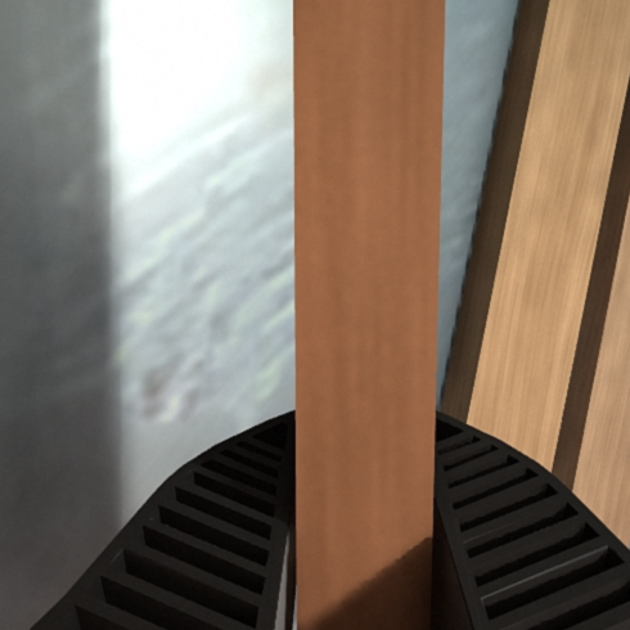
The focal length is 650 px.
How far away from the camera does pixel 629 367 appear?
0.32 metres

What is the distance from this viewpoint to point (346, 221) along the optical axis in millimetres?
65

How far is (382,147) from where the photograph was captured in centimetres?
6.4

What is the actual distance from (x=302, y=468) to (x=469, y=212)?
0.691 ft

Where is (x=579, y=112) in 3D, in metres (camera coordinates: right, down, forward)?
(0.110, -0.084, 0.270)

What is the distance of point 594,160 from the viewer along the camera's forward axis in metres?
0.28

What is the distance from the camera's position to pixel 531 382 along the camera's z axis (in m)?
0.27

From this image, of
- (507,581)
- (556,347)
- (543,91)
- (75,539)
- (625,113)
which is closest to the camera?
(507,581)

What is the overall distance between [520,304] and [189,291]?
0.14 meters

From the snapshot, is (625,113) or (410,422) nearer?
(410,422)

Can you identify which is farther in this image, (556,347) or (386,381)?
(556,347)

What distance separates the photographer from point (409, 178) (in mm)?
65

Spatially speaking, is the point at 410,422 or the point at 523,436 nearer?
the point at 410,422

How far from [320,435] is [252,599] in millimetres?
17

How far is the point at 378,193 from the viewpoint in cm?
6.5

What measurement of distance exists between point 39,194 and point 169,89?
0.05 m

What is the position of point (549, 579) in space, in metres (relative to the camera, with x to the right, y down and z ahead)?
(0.024, 0.026, 0.066)

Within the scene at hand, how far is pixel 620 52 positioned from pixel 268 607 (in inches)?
11.60

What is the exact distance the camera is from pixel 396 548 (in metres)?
0.07

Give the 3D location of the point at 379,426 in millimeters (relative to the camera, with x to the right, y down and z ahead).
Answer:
(7, 12, 68)

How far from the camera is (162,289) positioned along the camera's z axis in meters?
0.19

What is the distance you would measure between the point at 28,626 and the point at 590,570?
16.8 cm

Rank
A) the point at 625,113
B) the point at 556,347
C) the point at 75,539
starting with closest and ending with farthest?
the point at 75,539, the point at 556,347, the point at 625,113
